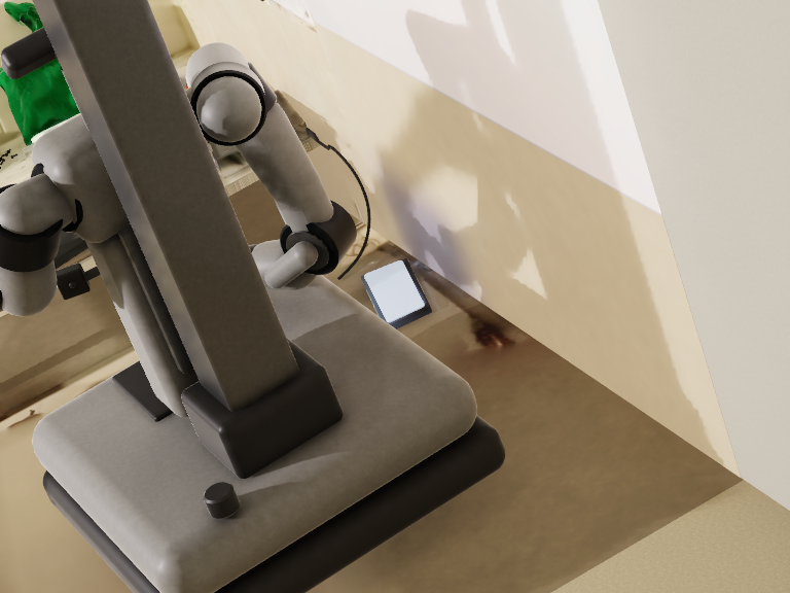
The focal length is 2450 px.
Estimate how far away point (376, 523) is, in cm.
309.0
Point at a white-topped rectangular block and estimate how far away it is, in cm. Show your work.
Location: (395, 284)
Edges: (373, 305), (419, 283)
Apparent size = √((419 - 373)² + (305 - 283)²) = 51 px
Physical size ≈ 7.7 cm
Depth = focal length · physical size / apparent size = 2450 · 7.7 / 51 = 369.9 cm
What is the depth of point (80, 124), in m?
3.03
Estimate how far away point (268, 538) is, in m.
3.02
